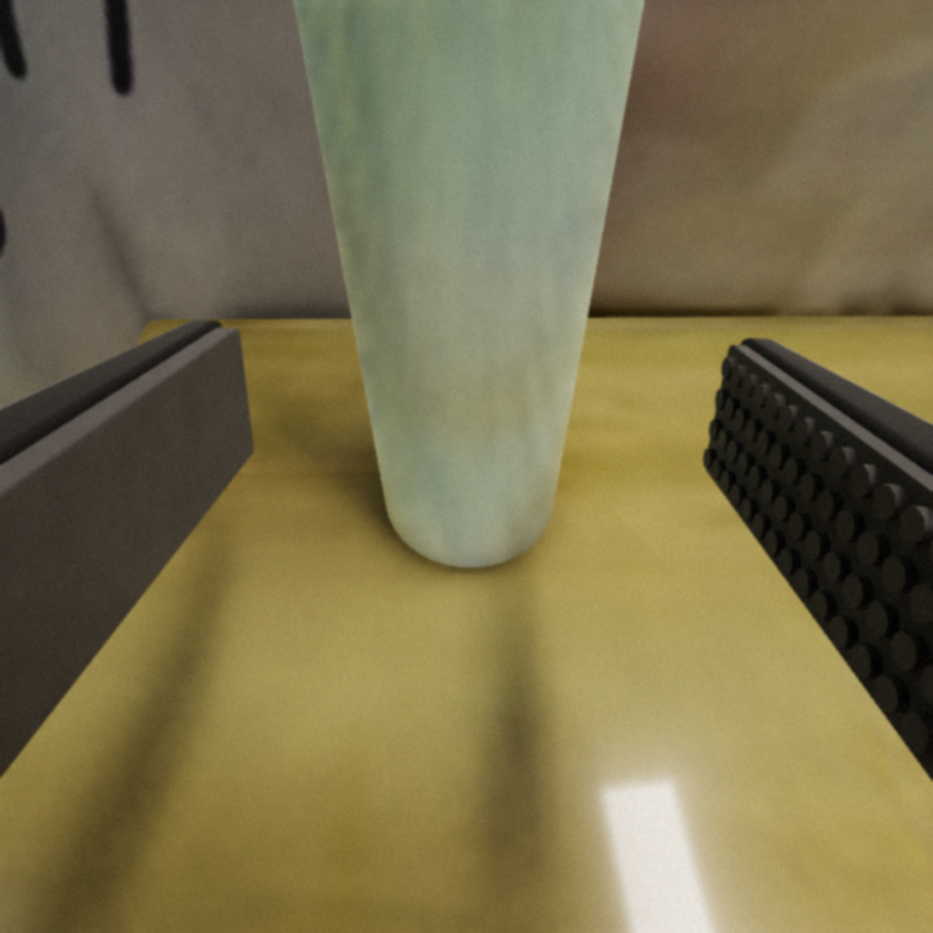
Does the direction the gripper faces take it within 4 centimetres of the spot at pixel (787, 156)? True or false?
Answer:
False.
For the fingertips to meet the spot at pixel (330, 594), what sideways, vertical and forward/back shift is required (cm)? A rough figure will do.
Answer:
left by 4 / down by 7 / forward by 4
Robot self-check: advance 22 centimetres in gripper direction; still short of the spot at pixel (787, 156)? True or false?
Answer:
False.
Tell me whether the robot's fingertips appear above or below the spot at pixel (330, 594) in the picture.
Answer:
Above.
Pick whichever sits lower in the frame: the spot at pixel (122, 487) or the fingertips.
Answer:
The spot at pixel (122, 487).
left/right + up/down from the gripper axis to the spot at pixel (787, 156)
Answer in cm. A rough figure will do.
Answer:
right by 9 / up by 3
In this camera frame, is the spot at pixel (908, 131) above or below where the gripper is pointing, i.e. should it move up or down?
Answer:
up
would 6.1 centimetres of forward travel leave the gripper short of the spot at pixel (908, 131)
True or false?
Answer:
True.
